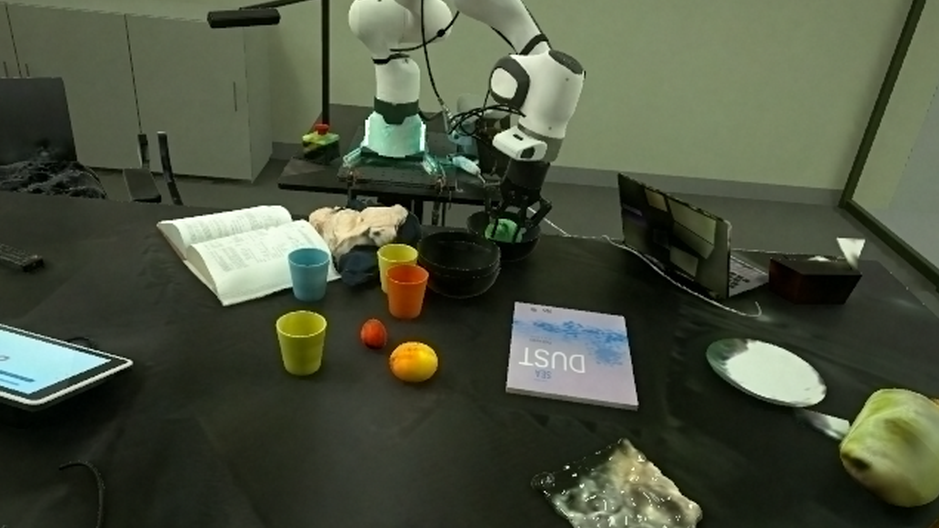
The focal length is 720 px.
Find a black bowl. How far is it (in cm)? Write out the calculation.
Pixel: (457, 266)
Opposite edges: (417, 250), (499, 258)
Apparent size = √((499 - 417)² + (258 - 250)²) = 82 px
Actual size ≈ 16.7 cm
Distance from the camera = focal length · actual size / apparent size = 720 · 16.7 / 82 = 146.6 cm
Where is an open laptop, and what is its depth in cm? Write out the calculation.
Pixel: (670, 235)
Opposite edges: (619, 203), (764, 283)
Apparent size = √((764 - 619)² + (283 - 203)²) = 166 px
Actual size ≈ 35.8 cm
Distance from the camera = focal length · actual size / apparent size = 720 · 35.8 / 166 = 155.3 cm
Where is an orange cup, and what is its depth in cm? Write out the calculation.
Pixel: (405, 289)
Opposite edges: (407, 264), (407, 319)
Apparent size = 319 - 264 = 55 px
Actual size ≈ 10.5 cm
Distance from the camera = focal length · actual size / apparent size = 720 · 10.5 / 55 = 137.5 cm
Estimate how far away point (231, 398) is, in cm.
110.1
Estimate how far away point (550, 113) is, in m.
1.253
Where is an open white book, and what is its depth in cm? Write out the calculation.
Pixel: (249, 266)
Opposite edges: (186, 264), (325, 243)
Apparent size = √((325 - 186)² + (264 - 243)²) = 141 px
Actual size ≈ 27.6 cm
Distance from the camera = focal length · actual size / apparent size = 720 · 27.6 / 141 = 140.9 cm
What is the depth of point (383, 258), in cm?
136.9
